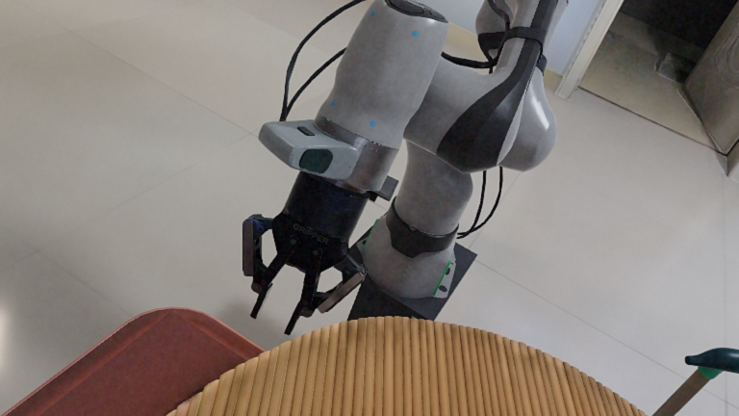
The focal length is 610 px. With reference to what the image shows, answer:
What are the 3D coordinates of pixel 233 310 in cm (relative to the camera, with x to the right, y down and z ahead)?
(-31.6, 23.8, 140.8)

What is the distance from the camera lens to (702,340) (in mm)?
1832

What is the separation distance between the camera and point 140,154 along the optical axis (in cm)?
175.6

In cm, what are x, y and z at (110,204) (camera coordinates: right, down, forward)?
(-66.8, -0.9, 156.2)

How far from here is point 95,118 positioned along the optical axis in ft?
5.996

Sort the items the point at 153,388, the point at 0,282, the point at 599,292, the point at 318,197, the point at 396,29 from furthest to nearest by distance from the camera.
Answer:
the point at 599,292 > the point at 0,282 > the point at 318,197 > the point at 396,29 > the point at 153,388

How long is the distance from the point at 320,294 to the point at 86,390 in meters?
0.283

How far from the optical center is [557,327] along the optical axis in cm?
168.7

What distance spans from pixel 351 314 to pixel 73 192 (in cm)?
86.4

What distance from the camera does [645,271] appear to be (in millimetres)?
2041

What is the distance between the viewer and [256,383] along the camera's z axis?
403mm

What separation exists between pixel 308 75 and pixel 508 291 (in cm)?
123.5

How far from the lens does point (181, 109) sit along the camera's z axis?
6.565 feet

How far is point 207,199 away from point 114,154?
0.998 feet

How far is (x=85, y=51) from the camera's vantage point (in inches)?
83.10

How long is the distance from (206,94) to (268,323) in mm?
1026

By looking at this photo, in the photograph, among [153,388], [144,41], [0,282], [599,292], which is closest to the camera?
[153,388]

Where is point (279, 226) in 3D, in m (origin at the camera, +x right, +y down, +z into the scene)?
(-0.091, 0.019, 0.616)

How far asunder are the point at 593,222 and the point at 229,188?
1294 mm

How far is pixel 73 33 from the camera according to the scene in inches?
86.06

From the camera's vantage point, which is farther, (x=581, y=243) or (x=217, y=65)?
(x=217, y=65)

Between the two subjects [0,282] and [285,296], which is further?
[285,296]

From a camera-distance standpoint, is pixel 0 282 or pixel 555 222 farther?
pixel 555 222
